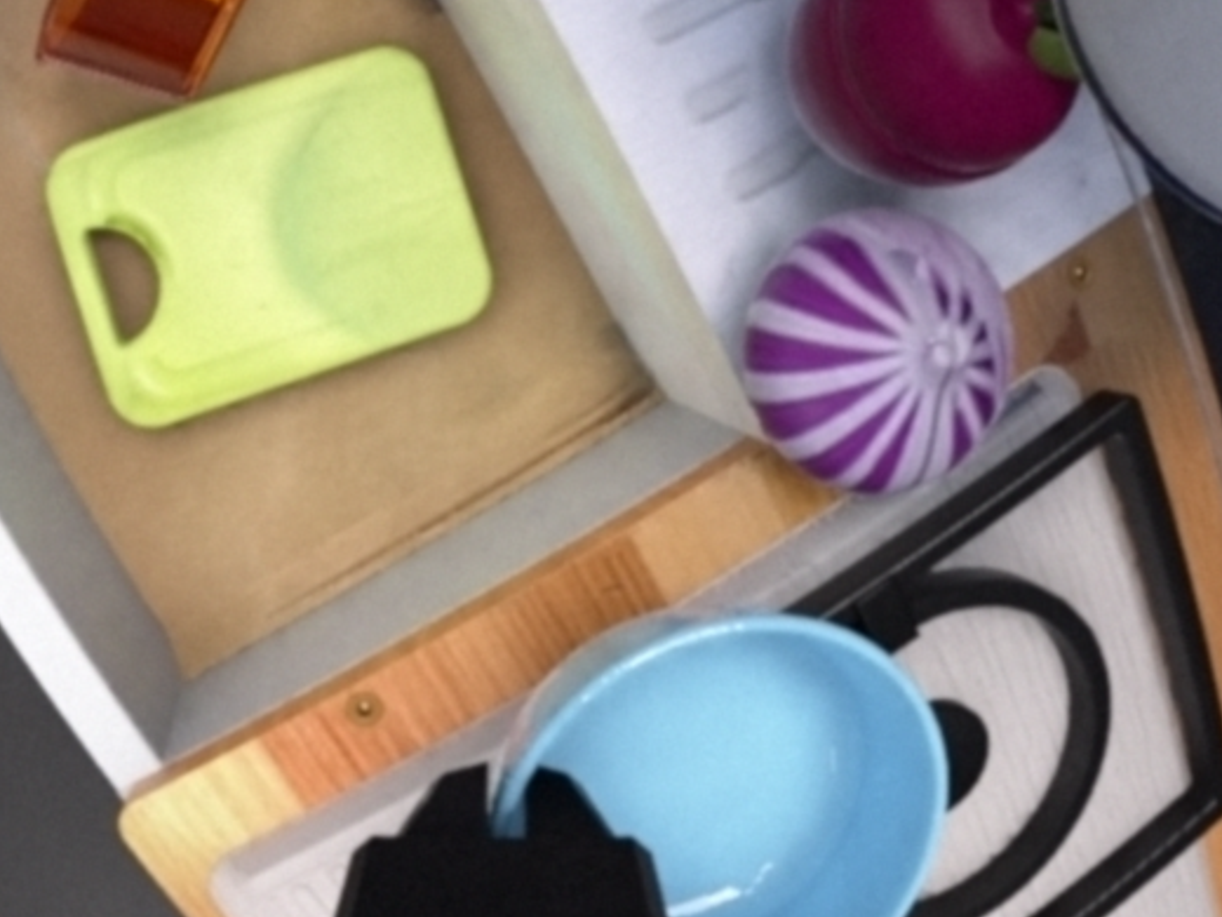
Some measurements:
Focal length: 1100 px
Is the stove burner grate nearer to the camera than the green cutting board located at (325, 217), or the other way round?

The stove burner grate.

Give the depth of the dark red onion located at (938, 1) relative to the camera.

0.167 metres.

open gripper how much for the green cutting board located at (325, 217)?

0.107 metres.

